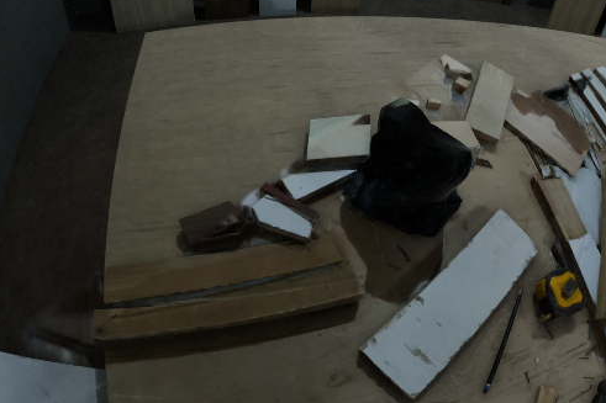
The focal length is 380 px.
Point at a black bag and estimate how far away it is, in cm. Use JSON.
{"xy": [385, 187], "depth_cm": 54.7}
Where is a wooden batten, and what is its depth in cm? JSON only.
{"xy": [205, 321], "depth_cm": 41.6}
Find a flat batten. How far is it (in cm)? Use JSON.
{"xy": [149, 276], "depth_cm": 45.2}
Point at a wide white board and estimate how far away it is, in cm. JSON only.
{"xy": [465, 284], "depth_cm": 50.4}
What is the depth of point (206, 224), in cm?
49.7
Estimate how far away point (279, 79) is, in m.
0.72
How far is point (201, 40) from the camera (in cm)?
76.8
